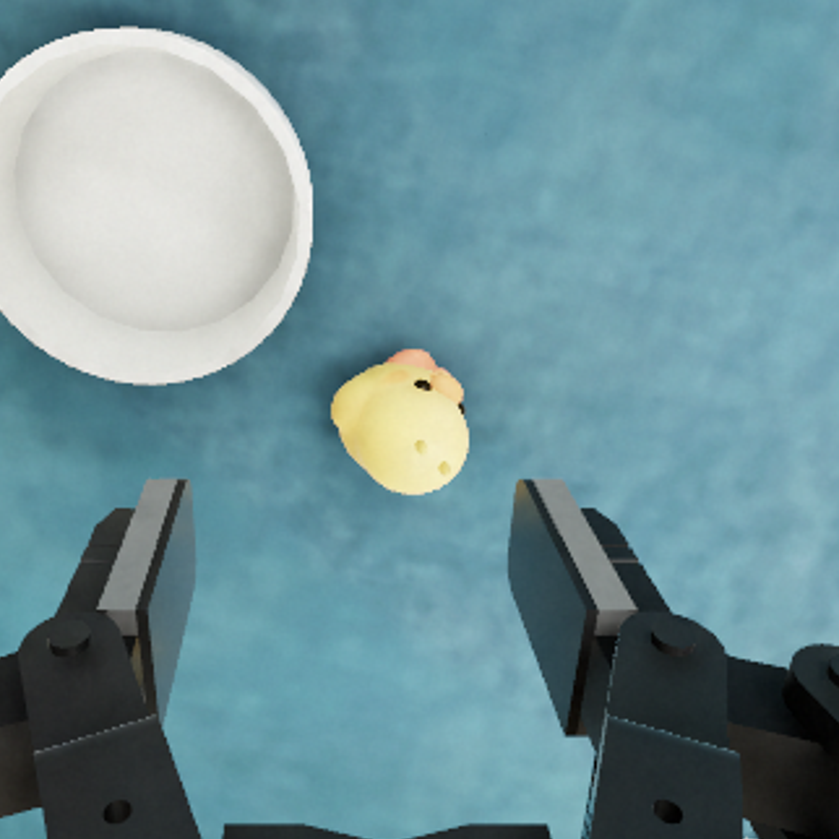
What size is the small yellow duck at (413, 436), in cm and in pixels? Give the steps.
True span: about 3.5 cm
Opposite edges: (375, 365), (440, 486)
Span in pixels = sqrt((440 - 375)^2 + (486 - 365)^2) = 137 px
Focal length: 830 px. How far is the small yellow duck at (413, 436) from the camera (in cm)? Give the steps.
Distance from the camera = focal length * true span / span in pixels = 830 * 3.5 / 137 = 21.2 cm
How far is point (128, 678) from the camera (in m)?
0.094
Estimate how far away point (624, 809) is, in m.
0.073
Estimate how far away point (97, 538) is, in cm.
12.9
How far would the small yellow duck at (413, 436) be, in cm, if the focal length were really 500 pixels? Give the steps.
Distance from the camera = focal length * true span / span in pixels = 500 * 3.5 / 137 = 12.8 cm
